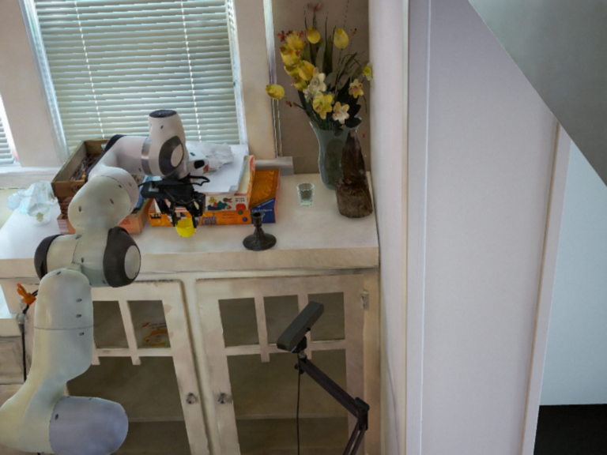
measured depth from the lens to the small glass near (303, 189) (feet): 7.2
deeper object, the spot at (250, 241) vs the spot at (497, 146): spot at (250, 241)
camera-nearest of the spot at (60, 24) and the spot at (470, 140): spot at (470, 140)
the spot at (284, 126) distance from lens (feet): 7.6
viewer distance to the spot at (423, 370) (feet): 3.3
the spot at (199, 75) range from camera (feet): 7.3
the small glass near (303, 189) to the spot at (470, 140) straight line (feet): 4.5
